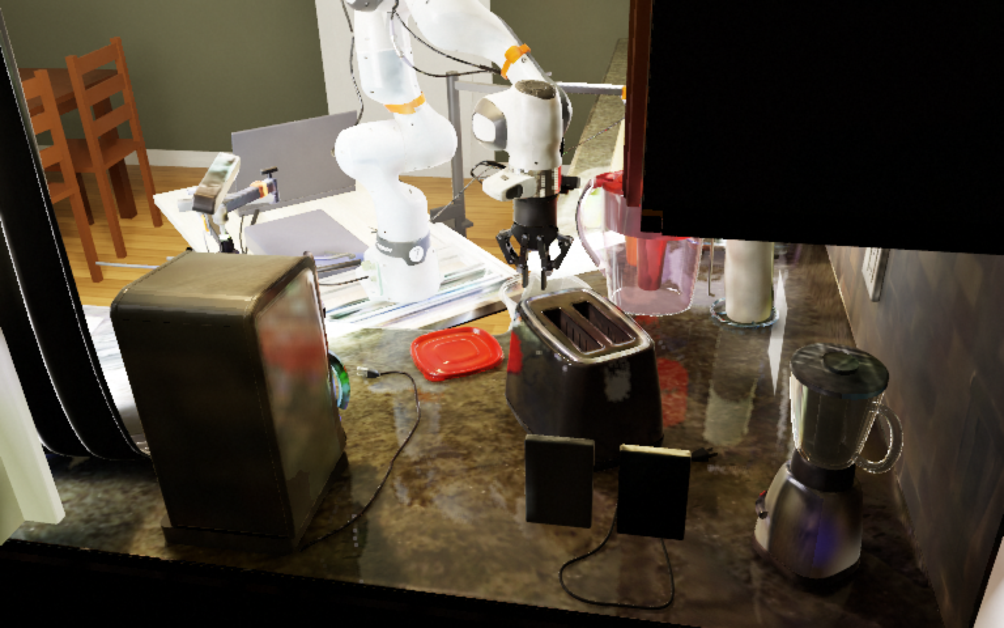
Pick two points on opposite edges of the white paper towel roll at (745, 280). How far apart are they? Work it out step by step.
Physical span ≈ 8.7 cm
Endpoints: (724, 280), (772, 281)
Apparent span = √((772 − 724)² + (281 − 280)²) = 48 px
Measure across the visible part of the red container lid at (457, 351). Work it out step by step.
Physical span ≈ 16.1 cm
Endpoints: (413, 361), (499, 343)
Apparent span = √((499 − 413)² + (361 − 343)²) = 88 px
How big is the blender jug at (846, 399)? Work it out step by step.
Physical span ≈ 14.1 cm
Endpoints: (845, 345), (848, 466)
Apparent span = √((848 − 845)² + (466 − 345)²) = 121 px
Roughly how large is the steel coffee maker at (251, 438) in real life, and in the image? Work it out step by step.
Physical span ≈ 40.7 cm
Endpoints: (206, 252), (280, 555)
Apparent span = √((280 − 206)² + (555 − 252)²) = 312 px
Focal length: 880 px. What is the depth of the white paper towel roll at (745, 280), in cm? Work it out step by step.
Depth = focal length × physical span ÷ apparent span = 880 × 8.7 ÷ 48 = 159.5 cm
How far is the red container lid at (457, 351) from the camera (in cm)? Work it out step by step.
Depth = focal length × physical span ÷ apparent span = 880 × 16.1 ÷ 88 = 161.0 cm
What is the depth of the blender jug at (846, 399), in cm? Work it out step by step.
Depth = focal length × physical span ÷ apparent span = 880 × 14.1 ÷ 121 = 102.5 cm
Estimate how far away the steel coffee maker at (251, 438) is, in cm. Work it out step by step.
Depth = focal length × physical span ÷ apparent span = 880 × 40.7 ÷ 312 = 114.8 cm
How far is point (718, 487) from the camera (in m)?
1.263
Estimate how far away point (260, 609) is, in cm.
117.8
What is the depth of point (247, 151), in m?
2.365
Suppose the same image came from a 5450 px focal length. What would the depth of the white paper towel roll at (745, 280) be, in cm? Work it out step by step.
Depth = focal length × physical span ÷ apparent span = 5450 × 8.7 ÷ 48 = 987.8 cm
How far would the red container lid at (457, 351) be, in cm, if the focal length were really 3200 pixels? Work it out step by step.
Depth = focal length × physical span ÷ apparent span = 3200 × 16.1 ÷ 88 = 585.5 cm
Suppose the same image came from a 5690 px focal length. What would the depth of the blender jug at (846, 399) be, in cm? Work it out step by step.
Depth = focal length × physical span ÷ apparent span = 5690 × 14.1 ÷ 121 = 663.0 cm
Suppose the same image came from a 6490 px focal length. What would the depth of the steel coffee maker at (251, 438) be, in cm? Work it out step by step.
Depth = focal length × physical span ÷ apparent span = 6490 × 40.7 ÷ 312 = 846.6 cm
